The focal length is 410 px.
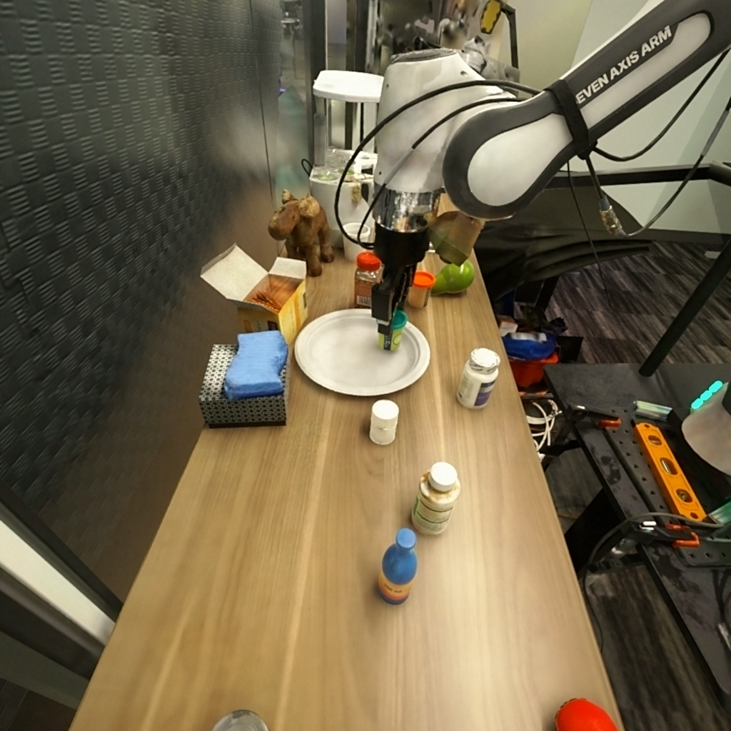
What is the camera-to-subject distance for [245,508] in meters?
0.470

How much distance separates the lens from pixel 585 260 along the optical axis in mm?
1428

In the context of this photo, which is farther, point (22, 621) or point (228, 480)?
point (228, 480)

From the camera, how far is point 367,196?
556 mm

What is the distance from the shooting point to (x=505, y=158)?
370mm

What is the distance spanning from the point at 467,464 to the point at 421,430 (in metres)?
0.076

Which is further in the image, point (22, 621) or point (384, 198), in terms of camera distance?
point (384, 198)

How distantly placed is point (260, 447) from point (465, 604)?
0.976 feet

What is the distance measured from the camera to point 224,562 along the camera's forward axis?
42.6 centimetres

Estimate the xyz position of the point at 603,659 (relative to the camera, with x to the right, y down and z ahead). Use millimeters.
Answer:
(750, 926, 1288)

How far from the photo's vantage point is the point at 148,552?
0.429 metres

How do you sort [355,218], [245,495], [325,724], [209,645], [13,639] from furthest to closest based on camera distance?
[355,218] > [245,495] > [209,645] > [325,724] > [13,639]

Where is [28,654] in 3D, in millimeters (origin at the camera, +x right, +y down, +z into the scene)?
(-266, 229, 323)

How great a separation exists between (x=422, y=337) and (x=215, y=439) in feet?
1.181

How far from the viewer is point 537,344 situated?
1792mm

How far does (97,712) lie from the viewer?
1.095 feet

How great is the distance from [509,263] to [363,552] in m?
1.255
